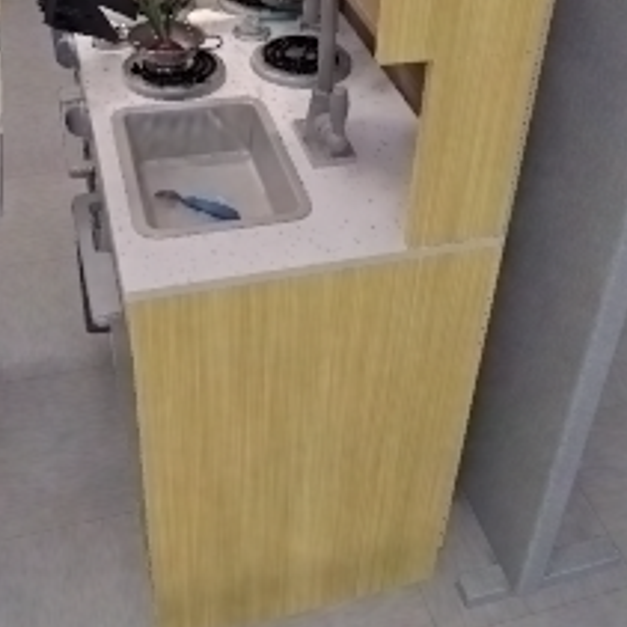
| estimated 3D distance, the point at (105, 402) to the silver colander at (147, 31) (centimetres) | 66.0 |
| estimated 3D distance, the tap spout at (325, 10) to the point at (37, 60) (centimetres) | 168.1 |
| estimated 3D distance, the point at (316, 429) to the point at (515, 277) (centimetres) | 30.3 |
| estimated 3D distance, the point at (417, 34) to the point at (497, 622) (centimetres) | 86.8 |
